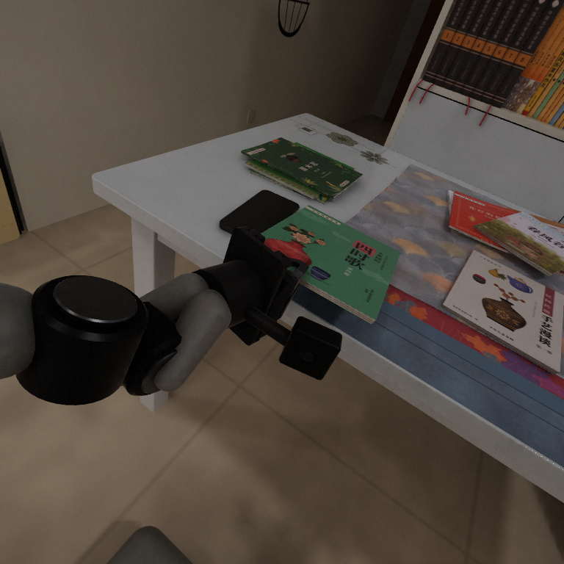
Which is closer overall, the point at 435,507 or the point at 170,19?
the point at 435,507

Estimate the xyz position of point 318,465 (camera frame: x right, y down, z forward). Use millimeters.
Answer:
(109, 552, 1060)

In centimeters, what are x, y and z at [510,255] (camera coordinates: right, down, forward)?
(46.6, -5.3, 72.2)

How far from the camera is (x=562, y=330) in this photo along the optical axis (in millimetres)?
549

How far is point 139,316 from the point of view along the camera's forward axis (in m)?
0.222

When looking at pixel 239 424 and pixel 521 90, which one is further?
pixel 239 424

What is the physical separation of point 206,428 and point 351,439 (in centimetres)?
46.5

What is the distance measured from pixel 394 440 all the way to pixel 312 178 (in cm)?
92.3

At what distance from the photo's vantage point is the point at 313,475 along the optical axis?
1036 mm

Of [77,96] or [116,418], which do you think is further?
[77,96]

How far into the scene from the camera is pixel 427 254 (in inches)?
25.41

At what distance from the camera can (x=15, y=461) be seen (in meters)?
0.891

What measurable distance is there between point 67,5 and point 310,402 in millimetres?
1594

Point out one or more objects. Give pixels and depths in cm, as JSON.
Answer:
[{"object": "white panel", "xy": [496, 170], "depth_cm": 96.4}, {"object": "white book", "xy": [488, 284], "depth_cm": 60.5}, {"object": "dark green book", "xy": [316, 165], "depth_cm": 80.0}, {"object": "red book", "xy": [462, 219], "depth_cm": 76.3}]

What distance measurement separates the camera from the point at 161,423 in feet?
3.429

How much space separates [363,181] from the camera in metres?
0.842

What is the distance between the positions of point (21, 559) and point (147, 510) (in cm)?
25.7

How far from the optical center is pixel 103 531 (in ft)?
2.724
